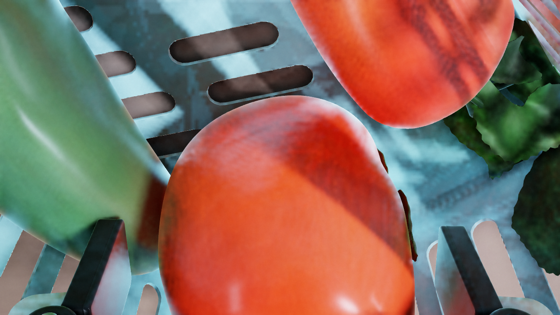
Determine whether the spot at (x=320, y=65) is positioned at a distance of less than 0.47 m from the camera. (yes/no)
Answer:
yes
Determine whether the spot at (x=120, y=63) is positioned at a distance of less than 0.084 m from the camera. (yes/no)
Answer:
no
Determine whether the spot at (x=336, y=161) is positioned at a distance of less than 0.096 m from the camera. (yes/no)
Answer:
no
Determine whether the spot at (x=31, y=278) is positioned at a distance of less than 0.3 m from the camera. (yes/no)
Answer:
yes
